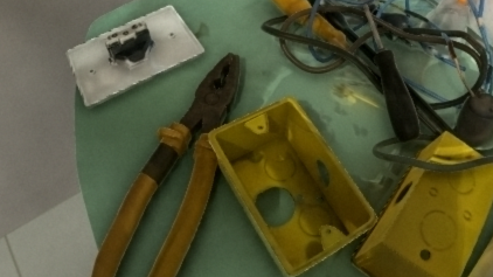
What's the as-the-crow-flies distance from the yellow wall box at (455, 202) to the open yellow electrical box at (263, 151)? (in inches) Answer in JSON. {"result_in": 6}
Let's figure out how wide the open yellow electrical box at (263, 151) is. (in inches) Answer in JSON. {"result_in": 3}
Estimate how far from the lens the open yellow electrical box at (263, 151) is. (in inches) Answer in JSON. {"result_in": 12}
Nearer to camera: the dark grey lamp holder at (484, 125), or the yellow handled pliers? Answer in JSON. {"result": "yellow handled pliers"}
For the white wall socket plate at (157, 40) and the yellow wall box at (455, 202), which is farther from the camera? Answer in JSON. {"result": "white wall socket plate"}
